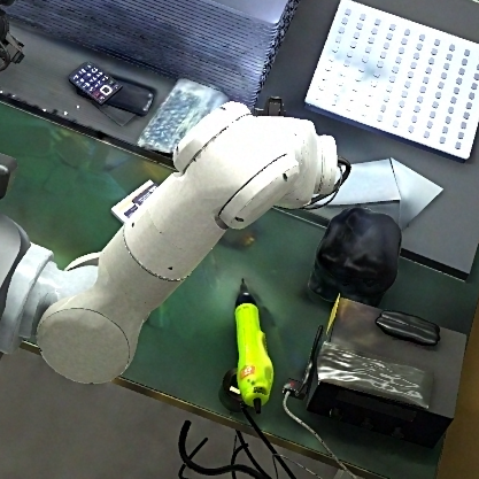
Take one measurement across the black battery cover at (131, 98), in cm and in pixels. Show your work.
True span ≈ 6.0 cm
Opposite edges: (116, 93), (151, 105)
Apparent span = √((151 − 116)² + (105 − 93)²) = 37 px
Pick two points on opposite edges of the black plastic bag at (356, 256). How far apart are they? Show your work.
True span ≈ 12.2 cm
Opposite edges: (317, 247), (398, 267)
Apparent span = √((398 − 317)² + (267 − 247)²) = 83 px
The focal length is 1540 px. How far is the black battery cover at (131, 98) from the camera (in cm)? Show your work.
Distance from the camera = focal length × true span / apparent span = 1540 × 6.0 / 37 = 249.7 cm
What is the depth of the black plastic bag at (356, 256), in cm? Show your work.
Distance from the camera = focal length × true span / apparent span = 1540 × 12.2 / 83 = 226.4 cm
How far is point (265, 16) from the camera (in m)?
2.317
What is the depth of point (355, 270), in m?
2.242
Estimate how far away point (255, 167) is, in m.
1.614
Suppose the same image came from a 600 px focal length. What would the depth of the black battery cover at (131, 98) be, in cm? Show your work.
Distance from the camera = focal length × true span / apparent span = 600 × 6.0 / 37 = 97.3 cm
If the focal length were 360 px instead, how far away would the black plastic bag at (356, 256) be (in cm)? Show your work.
Distance from the camera = focal length × true span / apparent span = 360 × 12.2 / 83 = 52.9 cm
